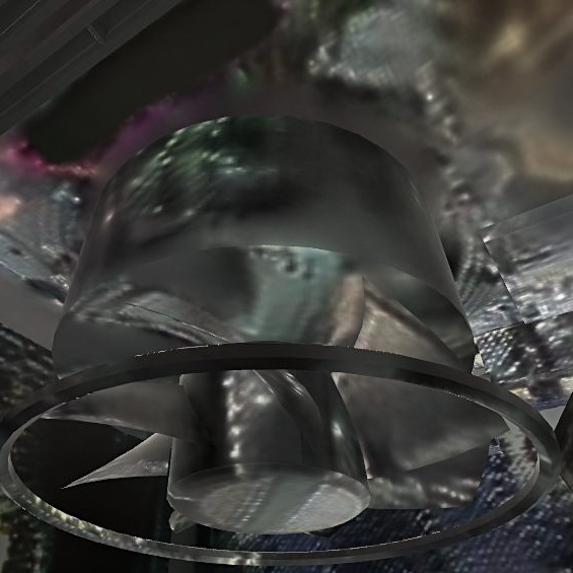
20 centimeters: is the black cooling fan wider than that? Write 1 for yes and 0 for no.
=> 0
